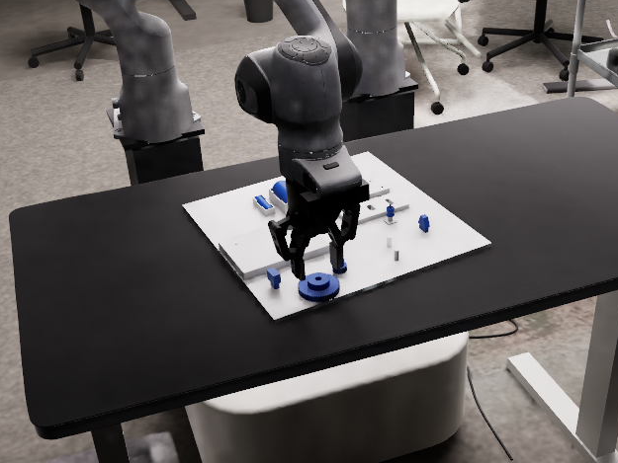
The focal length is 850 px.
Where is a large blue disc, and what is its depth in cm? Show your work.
Pixel: (322, 283)
Endpoints: (297, 287), (340, 287)
Span in the image = 340 - 297 = 43 px
Actual span ≈ 6.3 cm
Distance = focal length · actual span / span in the image = 850 · 6.3 / 43 = 124.5 cm
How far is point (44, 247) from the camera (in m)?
1.423
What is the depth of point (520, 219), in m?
1.412
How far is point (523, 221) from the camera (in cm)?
140.6
